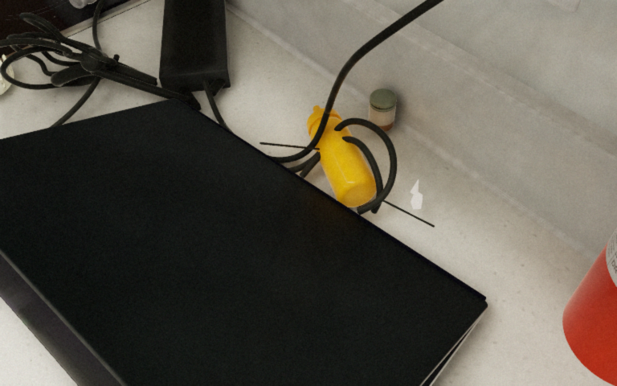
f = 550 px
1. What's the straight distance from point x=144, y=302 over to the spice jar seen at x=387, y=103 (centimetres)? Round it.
29
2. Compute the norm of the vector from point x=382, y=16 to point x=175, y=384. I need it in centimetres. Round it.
36
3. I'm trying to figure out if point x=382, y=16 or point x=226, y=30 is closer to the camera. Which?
point x=382, y=16
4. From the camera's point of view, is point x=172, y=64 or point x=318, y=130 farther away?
point x=172, y=64
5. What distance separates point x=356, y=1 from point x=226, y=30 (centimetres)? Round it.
17
